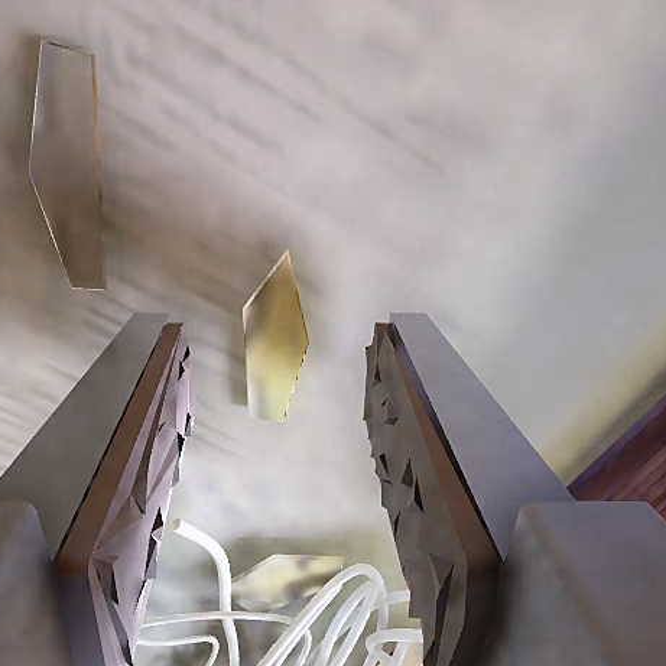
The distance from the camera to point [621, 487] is eighty-six millimetres.
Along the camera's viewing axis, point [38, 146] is sixty-three millimetres out.
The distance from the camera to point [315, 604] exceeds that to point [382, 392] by thirty millimetres.
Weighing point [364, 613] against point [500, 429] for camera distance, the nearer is point [500, 429].
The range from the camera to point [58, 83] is sixty-one millimetres.
